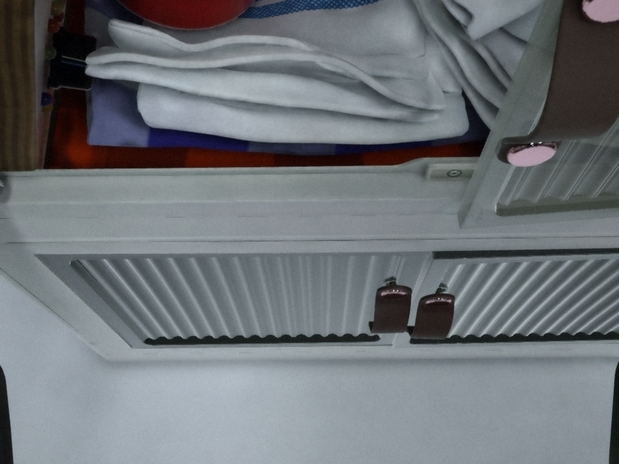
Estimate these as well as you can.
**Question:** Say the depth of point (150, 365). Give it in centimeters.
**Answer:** Roughly 59.1cm

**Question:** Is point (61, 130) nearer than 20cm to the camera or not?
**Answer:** No

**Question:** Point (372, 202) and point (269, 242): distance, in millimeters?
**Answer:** Roughly 64mm

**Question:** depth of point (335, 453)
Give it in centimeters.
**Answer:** Roughly 56.3cm

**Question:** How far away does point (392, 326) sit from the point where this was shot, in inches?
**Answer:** Roughly 17.3in

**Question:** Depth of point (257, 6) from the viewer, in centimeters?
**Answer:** Roughly 34.6cm

